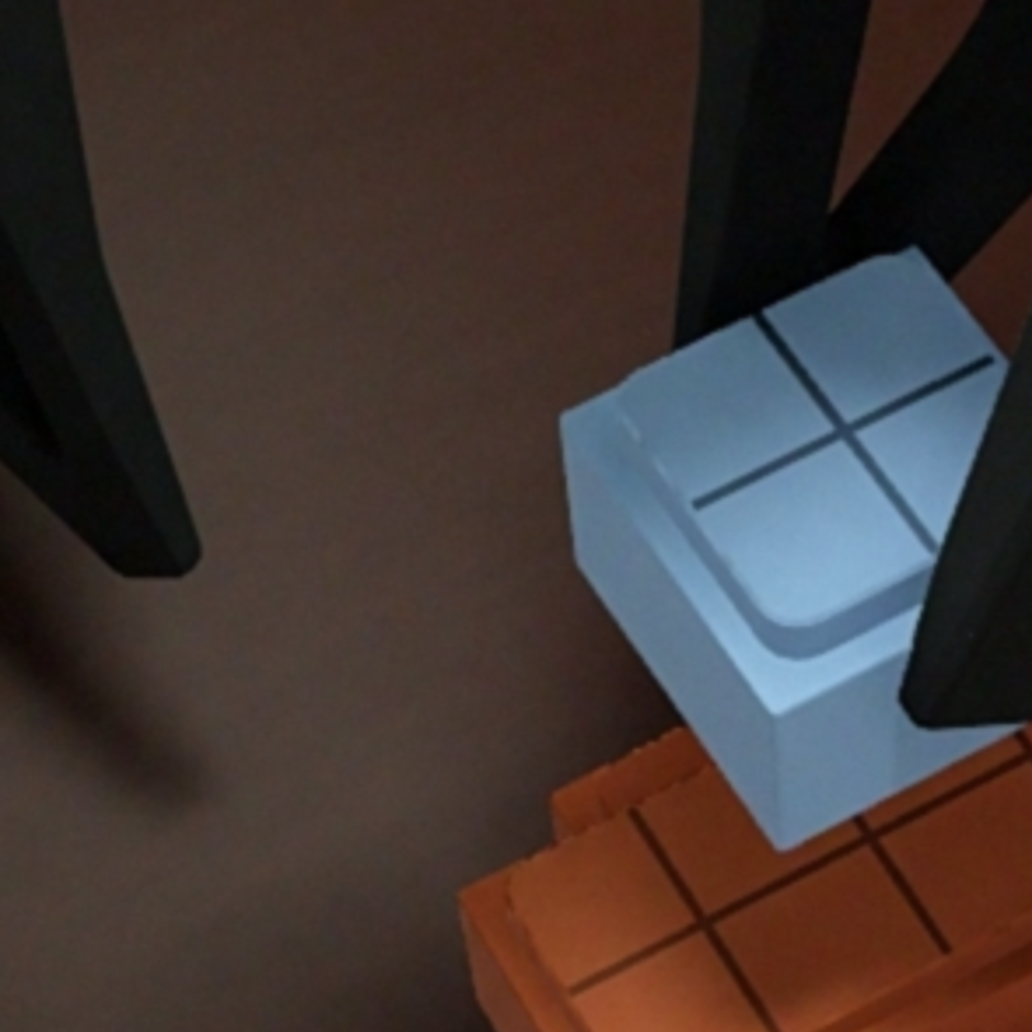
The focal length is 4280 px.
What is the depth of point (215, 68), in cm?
48.8
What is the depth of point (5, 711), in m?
0.442
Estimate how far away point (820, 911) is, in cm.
35.7
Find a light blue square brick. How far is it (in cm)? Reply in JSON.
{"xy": [725, 484], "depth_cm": 31.1}
